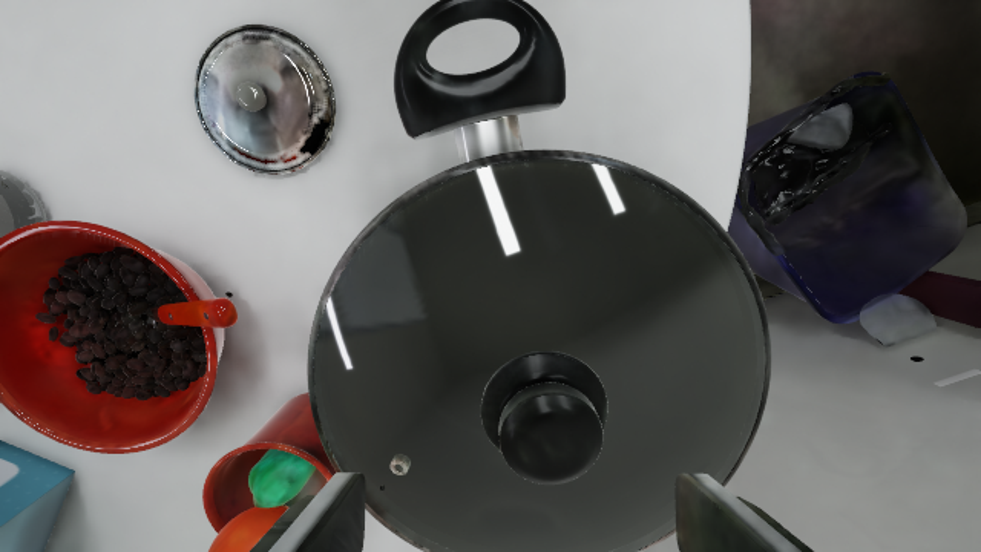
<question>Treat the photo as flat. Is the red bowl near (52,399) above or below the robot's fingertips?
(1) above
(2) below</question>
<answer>(1) above</answer>
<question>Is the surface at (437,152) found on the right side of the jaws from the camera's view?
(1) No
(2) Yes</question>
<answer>(1) No</answer>
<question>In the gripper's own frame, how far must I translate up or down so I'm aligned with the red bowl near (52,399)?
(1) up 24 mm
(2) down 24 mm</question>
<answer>(2) down 24 mm</answer>
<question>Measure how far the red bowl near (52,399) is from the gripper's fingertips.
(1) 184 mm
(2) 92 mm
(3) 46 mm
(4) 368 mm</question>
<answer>(4) 368 mm</answer>
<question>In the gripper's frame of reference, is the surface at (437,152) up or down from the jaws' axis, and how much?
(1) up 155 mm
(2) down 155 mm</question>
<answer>(1) up 155 mm</answer>
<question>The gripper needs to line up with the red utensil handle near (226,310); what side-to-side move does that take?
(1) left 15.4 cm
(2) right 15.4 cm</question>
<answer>(1) left 15.4 cm</answer>
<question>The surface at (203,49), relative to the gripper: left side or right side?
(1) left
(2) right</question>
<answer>(1) left</answer>
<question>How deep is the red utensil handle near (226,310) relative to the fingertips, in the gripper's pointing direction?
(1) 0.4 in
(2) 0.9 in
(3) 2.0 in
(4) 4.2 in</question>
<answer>(4) 4.2 in</answer>
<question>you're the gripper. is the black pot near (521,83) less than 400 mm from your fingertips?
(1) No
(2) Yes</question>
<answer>(2) Yes</answer>
